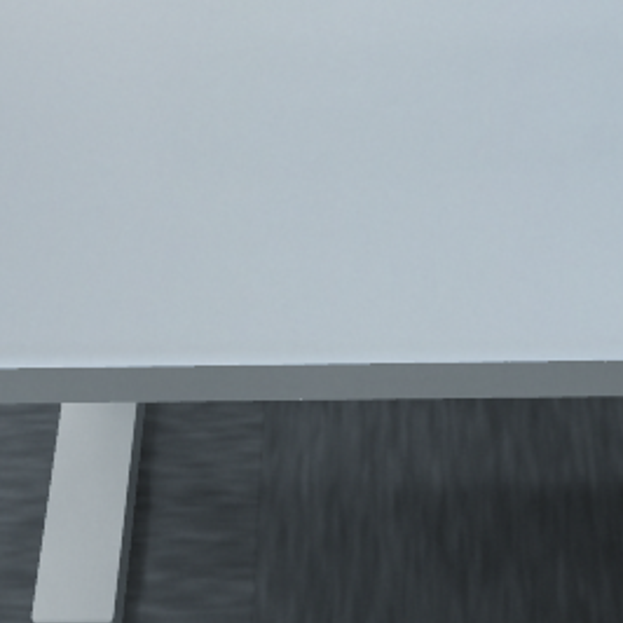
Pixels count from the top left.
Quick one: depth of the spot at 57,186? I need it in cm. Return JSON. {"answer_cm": 34.1}
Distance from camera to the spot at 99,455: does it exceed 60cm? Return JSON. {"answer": true}
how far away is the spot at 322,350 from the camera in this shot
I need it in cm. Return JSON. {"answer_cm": 30.7}
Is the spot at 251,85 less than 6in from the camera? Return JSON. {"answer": false}
